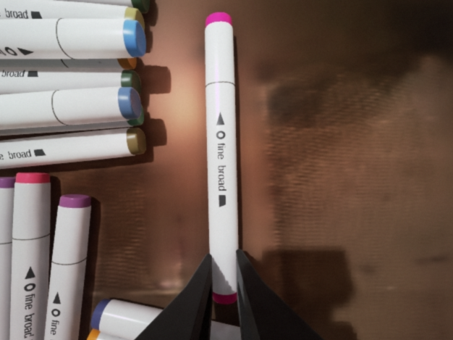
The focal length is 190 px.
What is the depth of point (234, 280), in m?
0.100
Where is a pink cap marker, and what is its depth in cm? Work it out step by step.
Position in the image: (219, 156)
Edges: (220, 81), (225, 304)
Apparent size = √((225 - 220)² + (304 - 81)²) = 223 px
True size ≈ 11.4 cm
Depth = focal length · true size / apparent size = 190 · 11.4 / 223 = 9.7 cm
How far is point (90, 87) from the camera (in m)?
0.102
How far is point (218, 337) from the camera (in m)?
0.102
